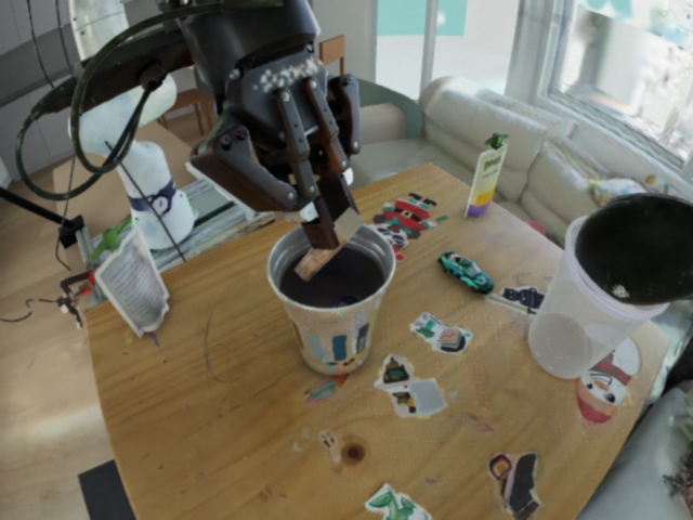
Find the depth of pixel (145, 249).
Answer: About 33.6 centimetres.
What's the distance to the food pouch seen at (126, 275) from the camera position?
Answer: About 30.6 centimetres.
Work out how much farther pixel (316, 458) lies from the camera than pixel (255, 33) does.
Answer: About 12.3 centimetres.
